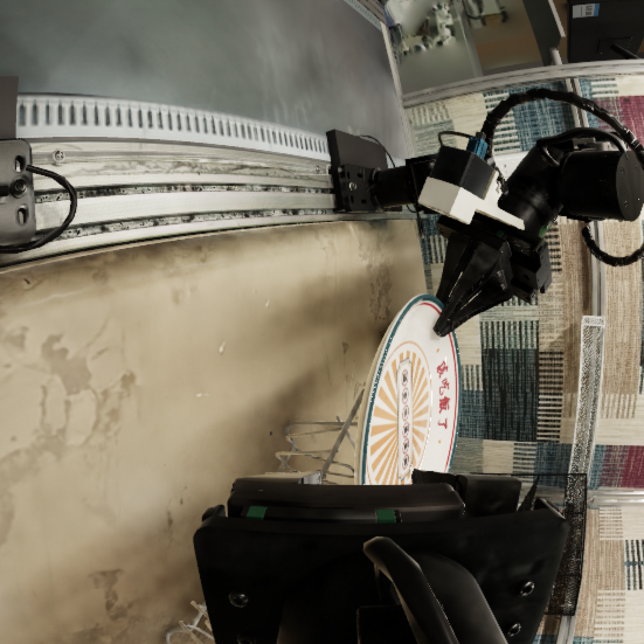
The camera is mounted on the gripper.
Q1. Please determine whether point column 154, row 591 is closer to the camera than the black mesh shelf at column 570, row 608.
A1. yes

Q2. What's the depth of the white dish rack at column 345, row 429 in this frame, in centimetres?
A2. 32.5 cm

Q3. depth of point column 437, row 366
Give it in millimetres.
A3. 333 mm

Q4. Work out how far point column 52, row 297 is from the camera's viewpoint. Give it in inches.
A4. 9.1 in

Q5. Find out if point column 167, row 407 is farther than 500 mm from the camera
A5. no

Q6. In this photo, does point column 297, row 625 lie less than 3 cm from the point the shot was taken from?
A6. no

